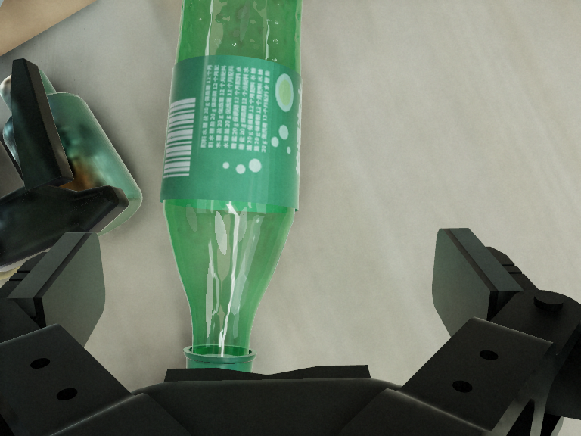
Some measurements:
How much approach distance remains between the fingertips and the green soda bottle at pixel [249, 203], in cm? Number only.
8.1
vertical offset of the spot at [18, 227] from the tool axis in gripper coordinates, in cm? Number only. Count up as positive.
-2.0
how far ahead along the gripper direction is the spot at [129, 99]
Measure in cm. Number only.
17.0
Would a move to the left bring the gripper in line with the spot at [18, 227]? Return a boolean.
true
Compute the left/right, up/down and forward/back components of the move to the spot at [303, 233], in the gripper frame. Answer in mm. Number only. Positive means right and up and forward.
(+16, -43, +124)
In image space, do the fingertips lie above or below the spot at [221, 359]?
above
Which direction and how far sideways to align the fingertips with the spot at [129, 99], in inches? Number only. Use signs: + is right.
-2.9
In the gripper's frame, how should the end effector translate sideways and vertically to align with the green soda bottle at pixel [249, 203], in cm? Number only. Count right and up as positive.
(-0.9, -1.3)
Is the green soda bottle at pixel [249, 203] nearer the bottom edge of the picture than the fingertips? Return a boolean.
false
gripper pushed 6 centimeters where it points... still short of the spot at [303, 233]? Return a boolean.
true
